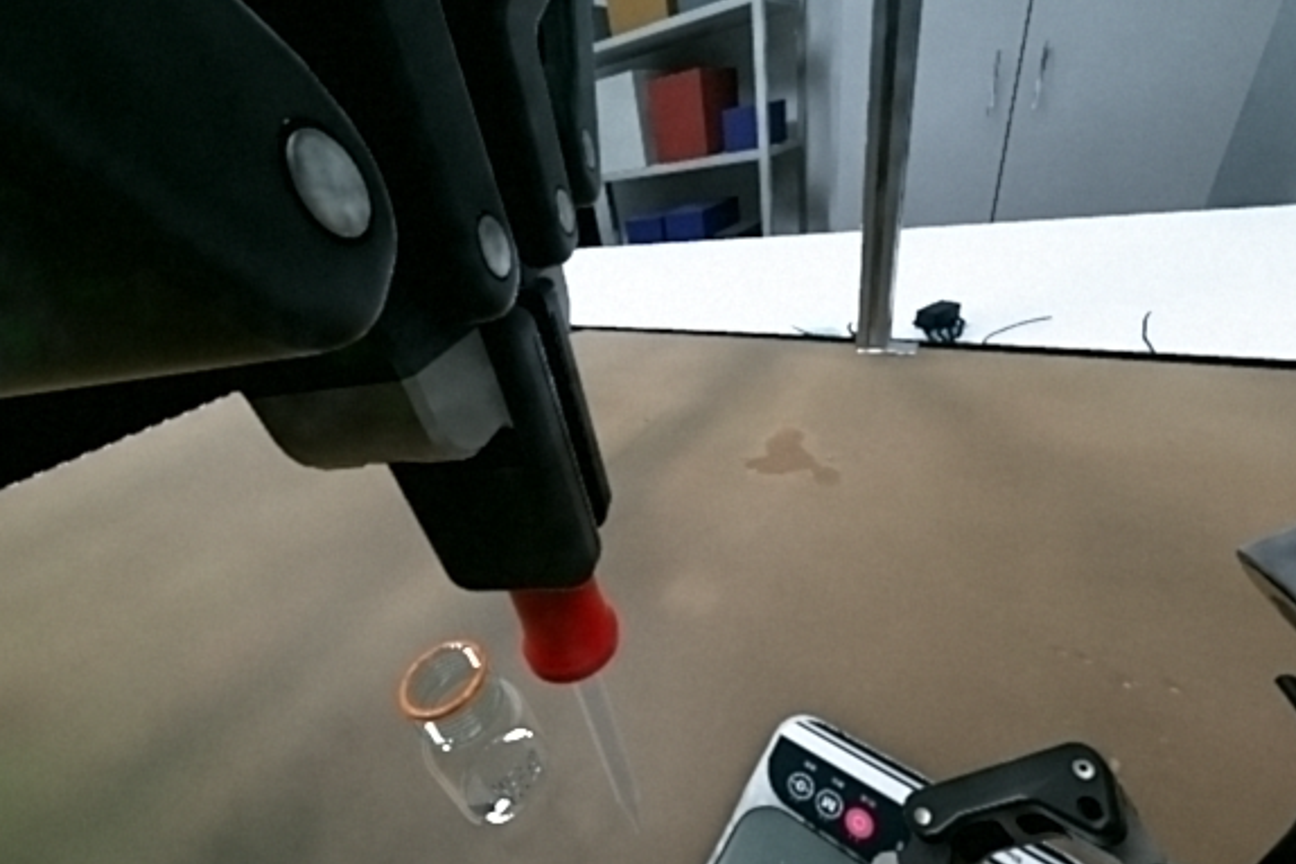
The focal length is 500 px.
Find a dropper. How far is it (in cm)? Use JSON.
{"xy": [563, 641], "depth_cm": 8.0}
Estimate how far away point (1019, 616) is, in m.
0.34
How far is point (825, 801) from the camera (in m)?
0.24
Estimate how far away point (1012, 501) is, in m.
0.42
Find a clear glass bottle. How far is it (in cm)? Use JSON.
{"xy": [468, 709], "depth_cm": 24.1}
